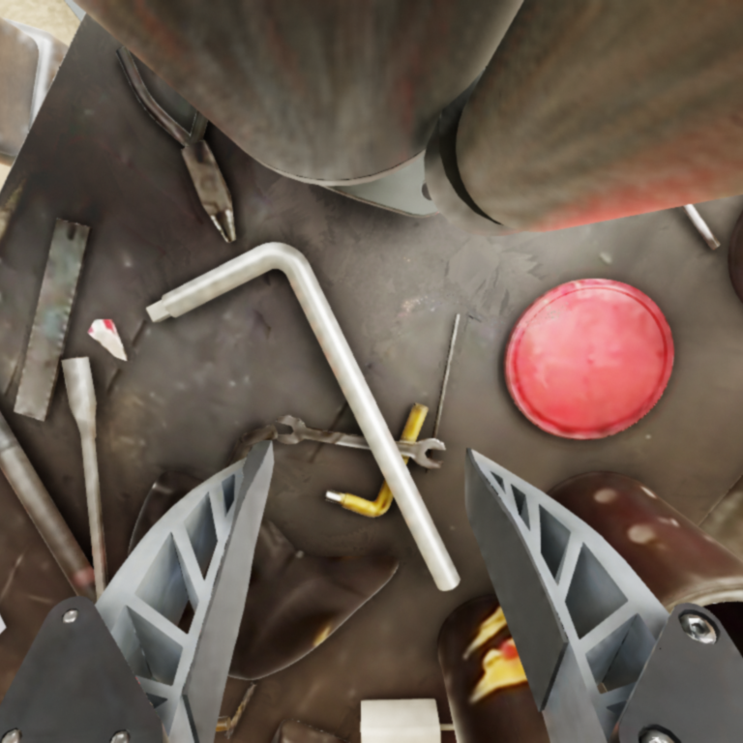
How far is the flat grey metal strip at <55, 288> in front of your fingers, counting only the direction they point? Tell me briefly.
It's 22.6 cm.
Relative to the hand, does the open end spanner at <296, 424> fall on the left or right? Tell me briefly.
Left for the open end spanner at <296, 424>.
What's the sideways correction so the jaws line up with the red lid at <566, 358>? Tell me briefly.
It comes to 14.4 cm right.
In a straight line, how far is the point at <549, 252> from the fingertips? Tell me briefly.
approx 26.1 cm
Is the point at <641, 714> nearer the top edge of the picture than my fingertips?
No.
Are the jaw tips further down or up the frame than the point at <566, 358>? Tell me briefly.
The jaw tips are further down in the frame.
